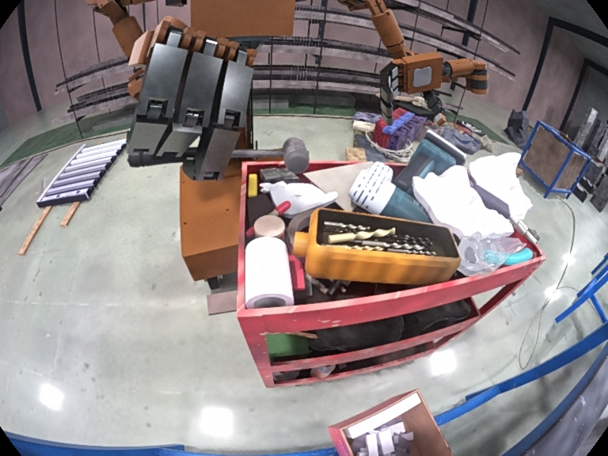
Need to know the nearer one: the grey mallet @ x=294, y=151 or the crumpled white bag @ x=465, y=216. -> the grey mallet
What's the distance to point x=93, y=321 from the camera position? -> approx. 82.4 centimeters
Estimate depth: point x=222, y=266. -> approx. 88.4 centimeters
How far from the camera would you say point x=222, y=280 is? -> approx. 108.7 centimeters
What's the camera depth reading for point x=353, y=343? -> approx. 52.6 centimeters
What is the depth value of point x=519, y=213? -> approx. 42.3 centimeters
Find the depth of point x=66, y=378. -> approx. 59.7 centimeters
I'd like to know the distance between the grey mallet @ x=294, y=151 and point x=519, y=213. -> approx. 52.6 centimeters
